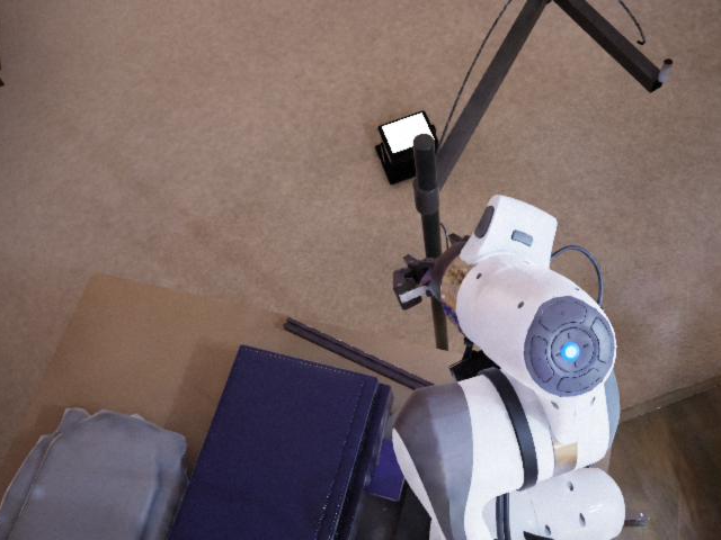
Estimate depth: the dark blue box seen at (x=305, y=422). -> Looks like 138 cm.
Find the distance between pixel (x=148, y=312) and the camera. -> 168 cm, roughly.
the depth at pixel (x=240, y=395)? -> 142 cm from the camera.
